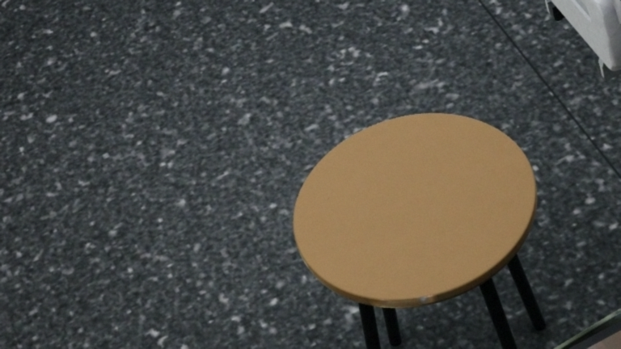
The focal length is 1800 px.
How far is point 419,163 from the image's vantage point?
2.45m

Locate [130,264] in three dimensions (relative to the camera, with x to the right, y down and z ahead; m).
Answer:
(-0.306, 0.153, 3.063)

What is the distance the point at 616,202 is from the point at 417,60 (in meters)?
0.51

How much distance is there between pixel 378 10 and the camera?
10.996 feet

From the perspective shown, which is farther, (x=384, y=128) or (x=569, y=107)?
(x=569, y=107)

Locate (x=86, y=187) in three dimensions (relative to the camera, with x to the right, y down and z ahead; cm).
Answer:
(-40.0, 2.4, 321.4)

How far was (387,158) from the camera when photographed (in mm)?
2469

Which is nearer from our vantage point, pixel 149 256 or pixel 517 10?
pixel 149 256

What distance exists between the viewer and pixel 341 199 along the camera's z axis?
2.44 meters

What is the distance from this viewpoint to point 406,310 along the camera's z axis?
9.372 ft

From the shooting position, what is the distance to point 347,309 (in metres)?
2.89

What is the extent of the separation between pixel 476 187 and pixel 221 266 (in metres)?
0.73

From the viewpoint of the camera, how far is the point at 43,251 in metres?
3.13

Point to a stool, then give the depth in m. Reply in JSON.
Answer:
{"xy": [445, 212], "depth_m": 2.378}

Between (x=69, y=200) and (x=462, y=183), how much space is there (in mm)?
1017

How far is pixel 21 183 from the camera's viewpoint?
10.697 feet

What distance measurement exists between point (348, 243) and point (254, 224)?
2.273ft

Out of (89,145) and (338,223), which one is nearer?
(338,223)
